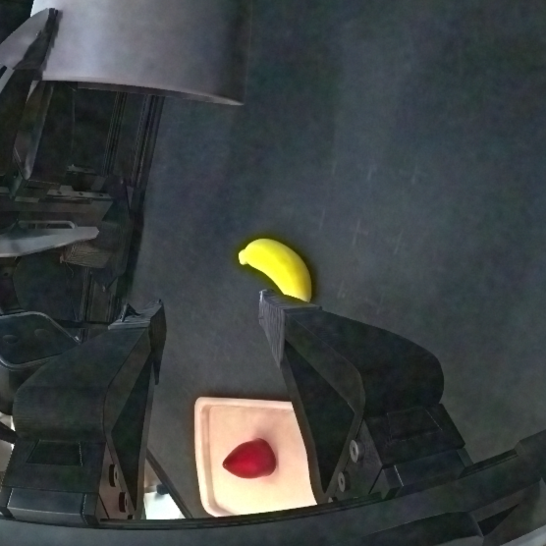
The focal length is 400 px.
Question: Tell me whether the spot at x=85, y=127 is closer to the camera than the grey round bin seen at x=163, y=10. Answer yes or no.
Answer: no

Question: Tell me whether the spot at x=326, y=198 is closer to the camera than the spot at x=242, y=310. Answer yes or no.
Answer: yes

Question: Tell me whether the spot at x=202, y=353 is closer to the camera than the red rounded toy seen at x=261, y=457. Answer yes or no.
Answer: no

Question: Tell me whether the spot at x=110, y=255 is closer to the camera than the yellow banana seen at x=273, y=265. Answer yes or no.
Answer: no

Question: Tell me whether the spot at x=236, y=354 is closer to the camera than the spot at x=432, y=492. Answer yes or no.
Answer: no

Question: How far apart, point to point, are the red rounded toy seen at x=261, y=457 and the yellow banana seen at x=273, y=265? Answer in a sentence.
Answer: The actual distance between the red rounded toy seen at x=261, y=457 and the yellow banana seen at x=273, y=265 is close to 18.0 centimeters.

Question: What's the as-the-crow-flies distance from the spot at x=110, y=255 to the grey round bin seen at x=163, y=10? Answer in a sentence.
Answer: The actual distance between the spot at x=110, y=255 and the grey round bin seen at x=163, y=10 is close to 55.1 centimeters.

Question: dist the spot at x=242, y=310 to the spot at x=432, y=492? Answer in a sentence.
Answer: distance from the spot at x=242, y=310 to the spot at x=432, y=492 is roughly 36.3 centimeters

